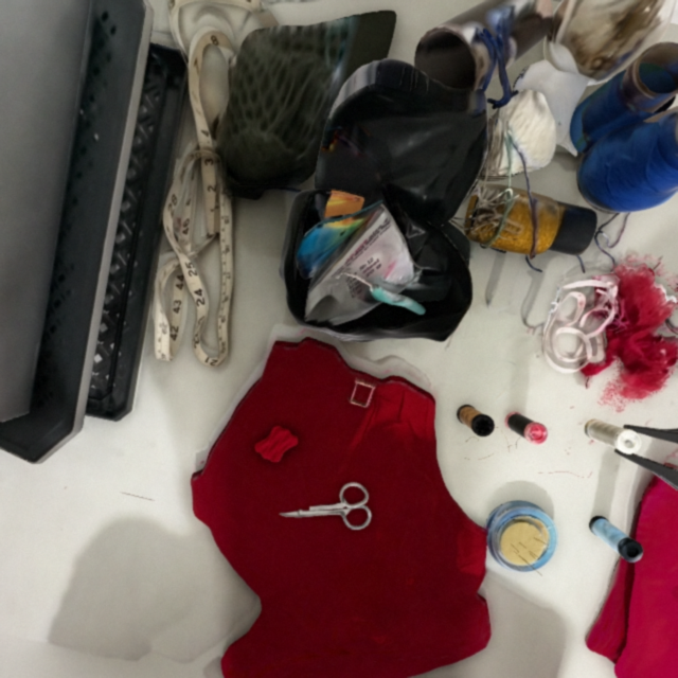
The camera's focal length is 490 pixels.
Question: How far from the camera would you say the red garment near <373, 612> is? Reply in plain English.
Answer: Looking through the camera, the red garment near <373, 612> is about 46.1 cm away.

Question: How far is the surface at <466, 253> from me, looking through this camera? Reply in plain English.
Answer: In this image, the depth of the surface at <466, 253> is roughly 41.3 cm.

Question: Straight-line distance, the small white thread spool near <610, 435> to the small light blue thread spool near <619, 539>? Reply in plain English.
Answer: A string stretched from the small white thread spool near <610, 435> to the small light blue thread spool near <619, 539> would measure 10.9 cm.

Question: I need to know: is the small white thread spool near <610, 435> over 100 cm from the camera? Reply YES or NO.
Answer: NO.

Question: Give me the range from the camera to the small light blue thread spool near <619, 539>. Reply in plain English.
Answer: The camera sees the small light blue thread spool near <619, 539> at a depth of 43.5 cm.

